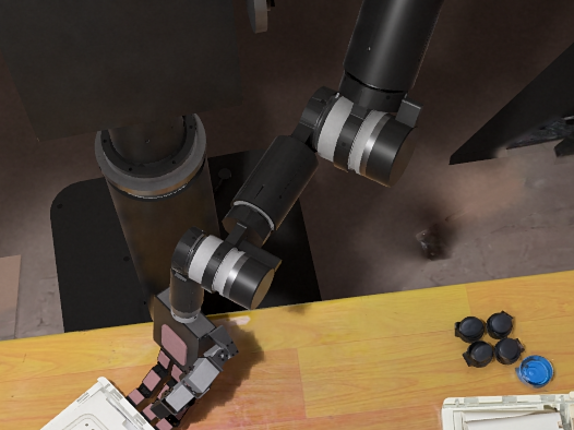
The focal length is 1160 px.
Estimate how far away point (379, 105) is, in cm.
163.6
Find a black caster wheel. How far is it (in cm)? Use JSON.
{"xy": [502, 350], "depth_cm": 202.7}
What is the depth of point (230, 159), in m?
2.51
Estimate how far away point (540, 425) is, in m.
1.92
